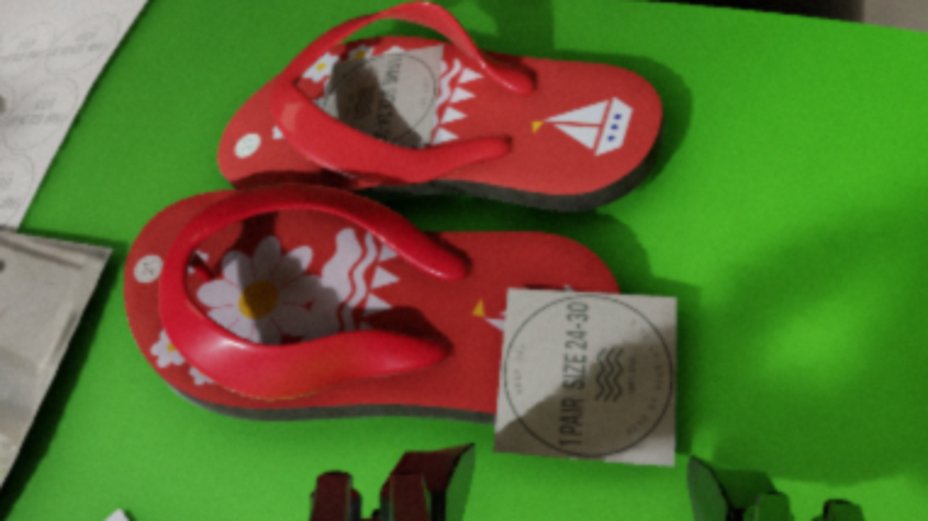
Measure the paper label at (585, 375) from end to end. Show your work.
Actual span ≈ 4.8 cm
Edge pixels: (501, 369), (674, 382)
Span in the image = √((674 − 501)² + (382 − 369)²) = 173 px
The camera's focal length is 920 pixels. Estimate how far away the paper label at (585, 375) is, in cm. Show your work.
Depth = focal length × actual span ÷ span in the image = 920 × 4.8 ÷ 173 = 25.5 cm
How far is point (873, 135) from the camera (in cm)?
28.3
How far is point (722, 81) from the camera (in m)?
0.31
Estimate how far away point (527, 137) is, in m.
0.30
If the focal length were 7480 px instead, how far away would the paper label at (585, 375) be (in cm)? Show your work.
Depth = focal length × actual span ÷ span in the image = 7480 × 4.8 ÷ 173 = 207.5 cm
